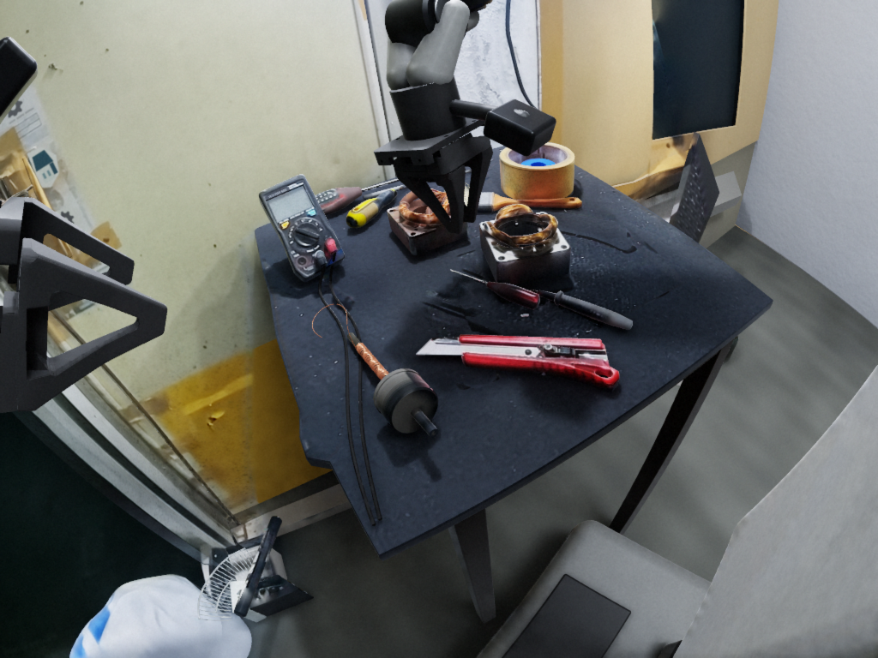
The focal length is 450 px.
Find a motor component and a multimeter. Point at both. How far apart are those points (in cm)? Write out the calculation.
Motor component: pixel (410, 402), depth ≈ 33.5 cm
Multimeter: pixel (286, 210), depth ≈ 49.5 cm
Difference across the image ≈ 24.8 cm
Depth difference = 49.5 − 33.5 = 16.0 cm
Total distance = √(difference across the image² + depth difference²) = √(24.8² + 16.0²) = 29.5 cm
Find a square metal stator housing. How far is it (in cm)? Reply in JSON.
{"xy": [531, 249], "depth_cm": 44.3}
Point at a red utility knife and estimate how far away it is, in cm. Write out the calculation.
Position in the image: (554, 361)
Edge pixels: (449, 337), (611, 367)
Apparent size = √((611 − 449)² + (367 − 337)²) = 165 px
Actual size ≈ 14.7 cm
Depth = focal length × actual size ÷ apparent size = 450 × 14.7 ÷ 165 = 40.1 cm
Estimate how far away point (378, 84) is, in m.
0.60
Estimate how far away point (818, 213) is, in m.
1.30
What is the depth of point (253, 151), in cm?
58.0
